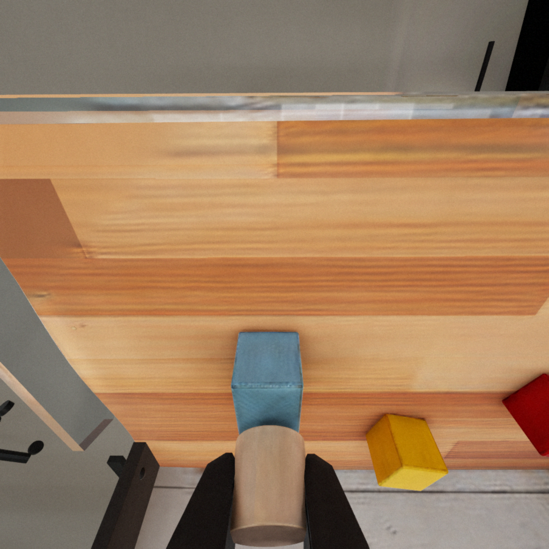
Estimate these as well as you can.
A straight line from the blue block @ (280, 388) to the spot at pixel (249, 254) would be 0.054 m long.
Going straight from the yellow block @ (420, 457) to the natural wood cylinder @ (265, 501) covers 0.110 m.
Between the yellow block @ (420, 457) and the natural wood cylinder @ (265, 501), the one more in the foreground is the natural wood cylinder.
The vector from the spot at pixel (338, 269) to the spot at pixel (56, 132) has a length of 0.103 m.
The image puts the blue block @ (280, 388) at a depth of 0.105 m.
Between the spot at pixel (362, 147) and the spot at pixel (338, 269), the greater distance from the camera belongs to the spot at pixel (338, 269).
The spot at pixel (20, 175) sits 0.088 m from the camera.
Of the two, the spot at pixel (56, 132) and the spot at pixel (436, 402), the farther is the spot at pixel (436, 402).
